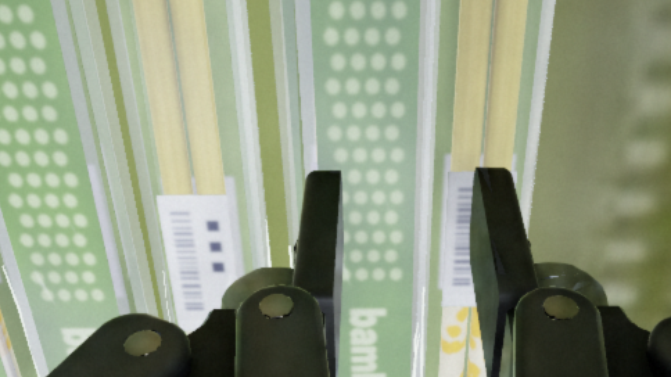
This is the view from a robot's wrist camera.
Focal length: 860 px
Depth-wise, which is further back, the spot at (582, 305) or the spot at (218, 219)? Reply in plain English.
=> Of the spot at (582, 305) and the spot at (218, 219), the camera is farther from the spot at (218, 219).
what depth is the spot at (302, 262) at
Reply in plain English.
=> From the lens, the spot at (302, 262) is about 13.9 centimetres away.
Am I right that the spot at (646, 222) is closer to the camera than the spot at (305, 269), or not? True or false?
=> false
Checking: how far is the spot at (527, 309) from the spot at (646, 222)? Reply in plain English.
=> The distance from the spot at (527, 309) to the spot at (646, 222) is 8.6 centimetres.
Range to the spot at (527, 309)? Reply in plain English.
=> Measured from the camera, the spot at (527, 309) is 12.3 centimetres away.
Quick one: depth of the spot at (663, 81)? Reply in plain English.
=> The spot at (663, 81) appears at a camera distance of 17.6 centimetres.
